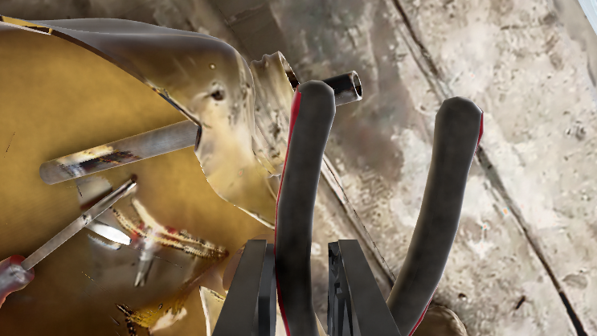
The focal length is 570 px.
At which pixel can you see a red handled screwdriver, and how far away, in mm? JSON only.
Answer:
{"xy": [7, 274], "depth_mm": 320}

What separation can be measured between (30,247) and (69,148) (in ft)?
0.23

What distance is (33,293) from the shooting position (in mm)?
346

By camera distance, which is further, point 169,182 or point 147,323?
point 147,323

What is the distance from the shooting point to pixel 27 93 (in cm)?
30.0

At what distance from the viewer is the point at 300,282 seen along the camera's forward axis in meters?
0.18

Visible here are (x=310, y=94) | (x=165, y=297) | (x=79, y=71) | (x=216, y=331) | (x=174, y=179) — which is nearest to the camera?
(x=216, y=331)

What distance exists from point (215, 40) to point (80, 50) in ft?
0.33

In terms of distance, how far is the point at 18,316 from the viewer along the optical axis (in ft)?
1.15

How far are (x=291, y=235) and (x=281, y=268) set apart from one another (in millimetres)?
13

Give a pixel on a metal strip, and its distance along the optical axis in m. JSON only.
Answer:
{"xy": [93, 164], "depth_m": 0.292}

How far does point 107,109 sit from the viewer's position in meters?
0.30

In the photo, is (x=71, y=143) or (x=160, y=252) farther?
(x=160, y=252)

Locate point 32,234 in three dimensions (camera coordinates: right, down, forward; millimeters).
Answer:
(-154, 38, 331)

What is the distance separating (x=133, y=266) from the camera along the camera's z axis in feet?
1.11

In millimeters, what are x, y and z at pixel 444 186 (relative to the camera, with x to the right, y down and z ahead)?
(42, 5, 164)

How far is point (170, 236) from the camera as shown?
1.087 ft

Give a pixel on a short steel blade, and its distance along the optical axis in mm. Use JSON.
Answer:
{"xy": [99, 226], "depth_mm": 326}

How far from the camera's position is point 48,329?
1.167 ft

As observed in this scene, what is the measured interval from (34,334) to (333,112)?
29.2 centimetres

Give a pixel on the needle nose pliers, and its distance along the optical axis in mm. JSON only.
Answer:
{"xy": [295, 252], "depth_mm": 172}
